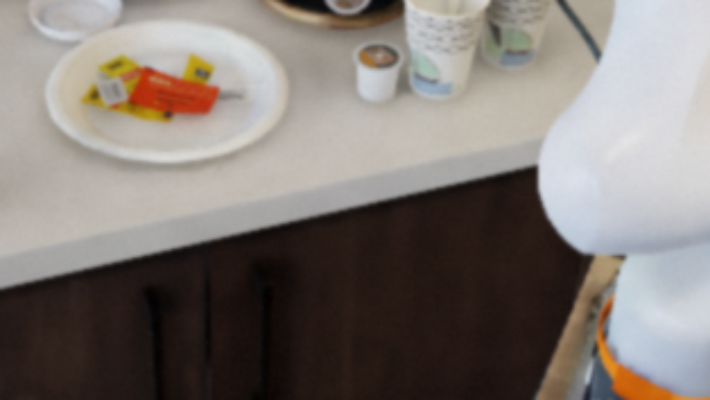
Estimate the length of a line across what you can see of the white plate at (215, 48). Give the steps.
Physical size: about 22.8 cm
Edges: (45, 91), (287, 91)
Size in pixels = 287 - 45 = 242 px
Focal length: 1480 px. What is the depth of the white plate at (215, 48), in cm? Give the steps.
Distance = focal length * physical size / size in pixels = 1480 * 22.8 / 242 = 139.4 cm
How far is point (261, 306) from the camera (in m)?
1.432
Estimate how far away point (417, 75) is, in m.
1.513
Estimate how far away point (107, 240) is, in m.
1.315
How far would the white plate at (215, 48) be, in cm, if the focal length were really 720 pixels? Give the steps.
Distance = focal length * physical size / size in pixels = 720 * 22.8 / 242 = 67.8 cm
